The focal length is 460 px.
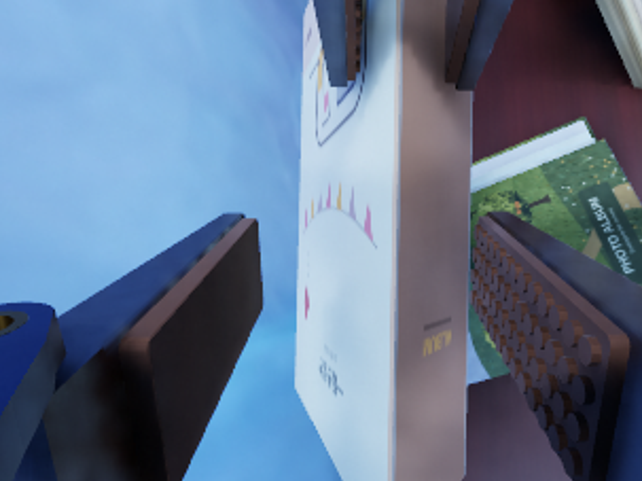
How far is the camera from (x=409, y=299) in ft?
0.32

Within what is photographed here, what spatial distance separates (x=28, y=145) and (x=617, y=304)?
17.0cm

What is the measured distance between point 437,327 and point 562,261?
52 millimetres

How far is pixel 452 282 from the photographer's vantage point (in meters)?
0.12

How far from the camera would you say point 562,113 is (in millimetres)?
339

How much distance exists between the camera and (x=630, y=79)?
1.054 ft

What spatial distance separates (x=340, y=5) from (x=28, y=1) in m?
0.12

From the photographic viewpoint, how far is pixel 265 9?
295mm

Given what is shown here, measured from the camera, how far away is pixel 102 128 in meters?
0.18

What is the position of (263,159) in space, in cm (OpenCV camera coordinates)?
(-3.1, -4.7, 27.6)

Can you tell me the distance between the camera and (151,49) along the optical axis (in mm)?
209

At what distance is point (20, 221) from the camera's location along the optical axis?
14.7cm

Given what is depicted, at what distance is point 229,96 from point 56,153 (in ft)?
0.36

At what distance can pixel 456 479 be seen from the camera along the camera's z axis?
124 mm

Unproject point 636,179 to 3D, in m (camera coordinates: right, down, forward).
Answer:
(0.223, -0.043, 0.305)

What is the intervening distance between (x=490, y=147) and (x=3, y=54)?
313 mm

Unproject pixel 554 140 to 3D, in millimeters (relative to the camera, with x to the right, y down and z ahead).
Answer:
(178, -75, 335)
